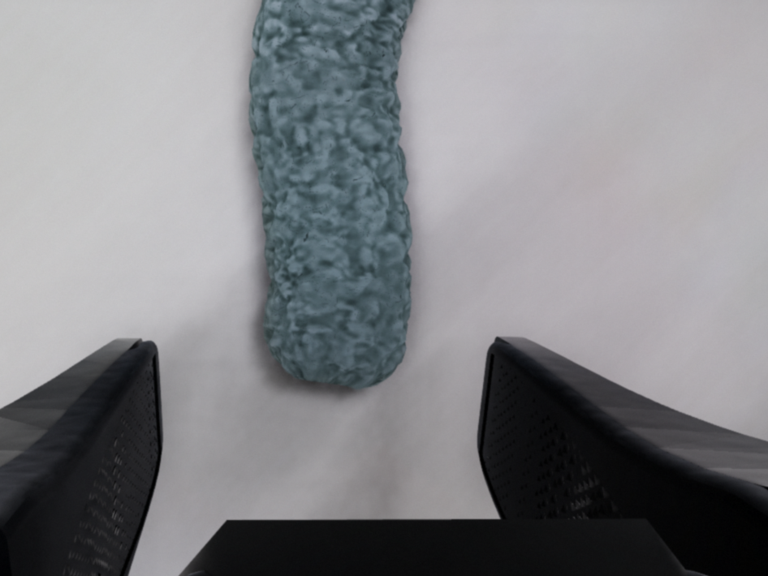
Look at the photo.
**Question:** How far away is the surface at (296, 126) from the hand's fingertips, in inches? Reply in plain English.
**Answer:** My estimate: 2.2 inches.

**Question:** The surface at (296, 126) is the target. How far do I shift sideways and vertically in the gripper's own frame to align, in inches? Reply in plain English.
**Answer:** Shift 0.1 inches left and 1.5 inches up.

